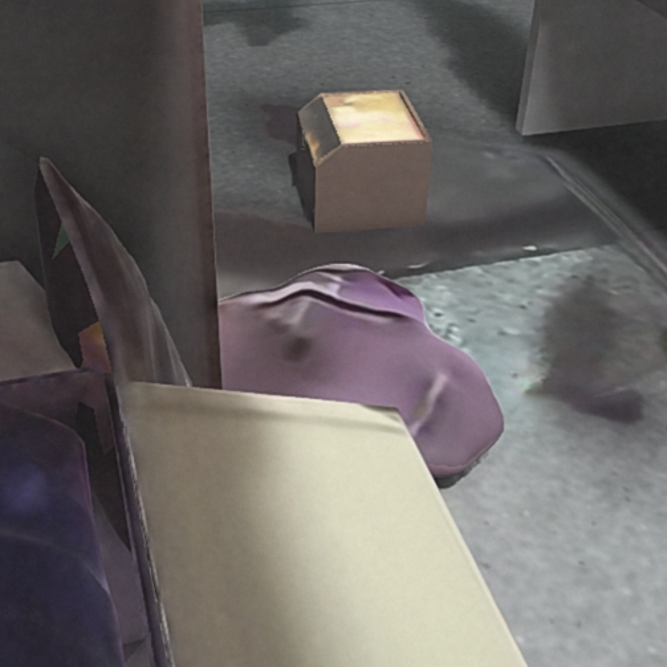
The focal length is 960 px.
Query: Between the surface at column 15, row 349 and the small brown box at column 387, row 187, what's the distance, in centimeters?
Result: Close to 57.2 centimetres.
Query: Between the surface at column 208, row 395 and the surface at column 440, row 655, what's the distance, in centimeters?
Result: Close to 10.9 centimetres.
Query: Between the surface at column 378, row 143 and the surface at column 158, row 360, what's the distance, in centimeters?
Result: Close to 50.7 centimetres.
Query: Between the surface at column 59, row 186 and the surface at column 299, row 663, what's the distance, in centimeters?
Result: Close to 16.6 centimetres.
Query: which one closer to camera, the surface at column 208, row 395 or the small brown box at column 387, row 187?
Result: The surface at column 208, row 395 is nearer.
